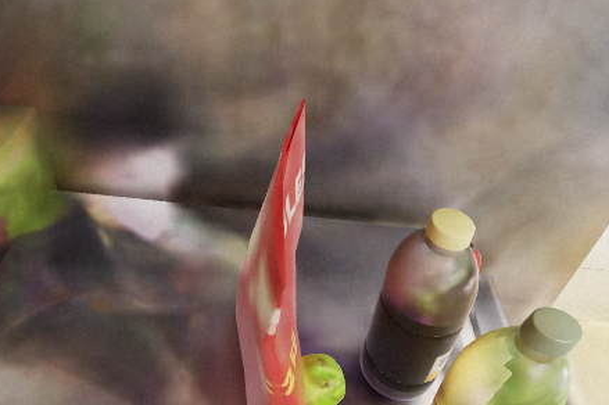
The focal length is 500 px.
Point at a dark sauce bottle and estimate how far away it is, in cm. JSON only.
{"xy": [409, 358], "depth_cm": 50.7}
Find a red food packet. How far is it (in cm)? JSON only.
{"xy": [269, 340], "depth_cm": 33.0}
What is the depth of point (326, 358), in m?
0.43
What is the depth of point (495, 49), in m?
0.62
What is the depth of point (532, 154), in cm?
72.0
